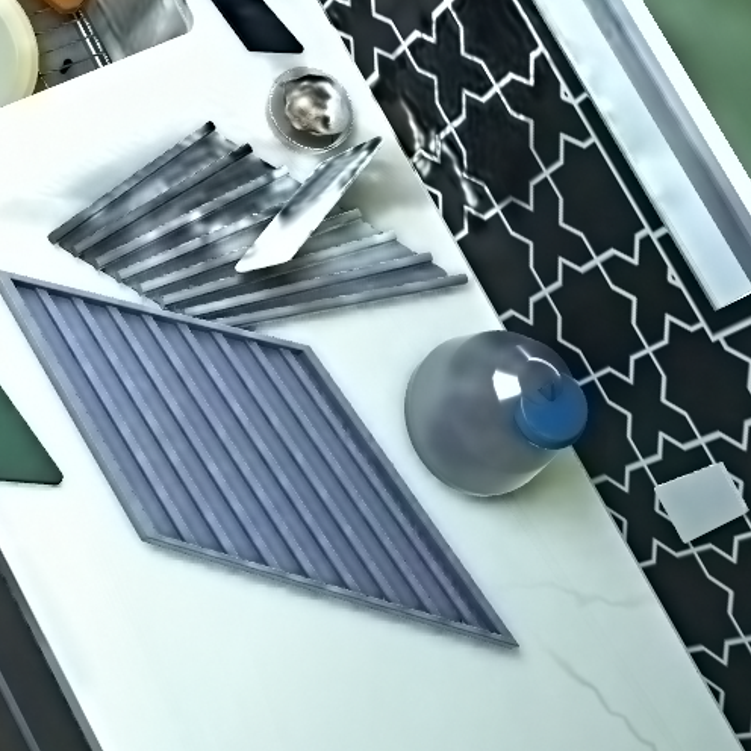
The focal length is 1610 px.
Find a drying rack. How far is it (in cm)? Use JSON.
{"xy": [270, 247], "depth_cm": 175.4}
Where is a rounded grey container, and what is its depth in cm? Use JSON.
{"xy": [476, 436], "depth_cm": 171.5}
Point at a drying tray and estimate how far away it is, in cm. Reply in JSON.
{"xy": [279, 488], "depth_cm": 171.9}
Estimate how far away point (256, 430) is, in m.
1.732
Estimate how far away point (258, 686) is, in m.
1.644
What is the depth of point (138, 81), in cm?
183.0
